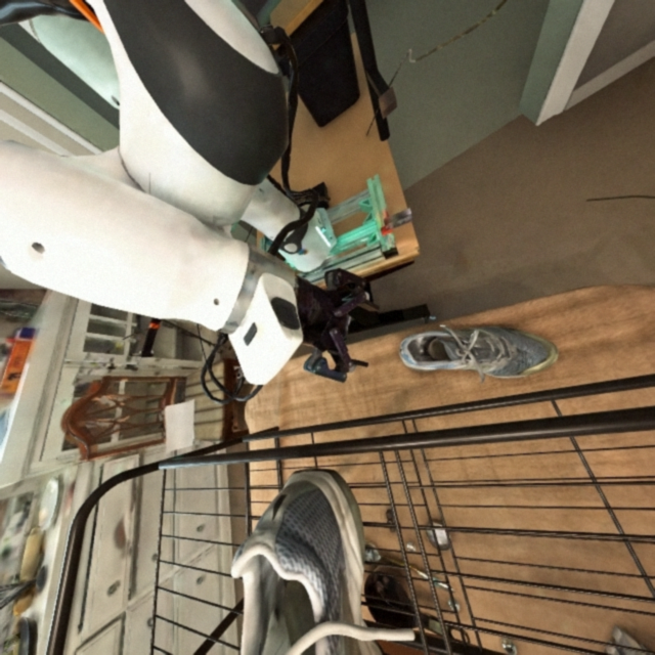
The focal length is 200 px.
When you look at this picture and think about how far things are from the camera, which would you say is nearer, the sneaker at pixel x=454, y=353 or the black metal shoe rack at pixel x=415, y=439?
A. the black metal shoe rack
B. the sneaker
Answer:
A.
Which is closer to where the photo was taken from, point x=76, y=10 or the wooden chair at pixel x=215, y=426?
A. point x=76, y=10
B. the wooden chair at pixel x=215, y=426
Answer:
A.
Work out how far point x=45, y=165 is from the camera's viewpoint.
A. 44 cm
B. 22 cm
C. 11 cm
D. 89 cm
Answer:
C.
Out of point x=248, y=581 and point x=132, y=368, which one is the farther away?
A. point x=132, y=368
B. point x=248, y=581
Answer:
A.
How far away does point x=138, y=74 sit from the point where this was shot?
A. 11 cm
B. 6 cm
Answer:
A.
Tell me the distance from the camera to point x=520, y=326.
A. 42 cm
B. 59 cm
C. 83 cm
Answer:
A.
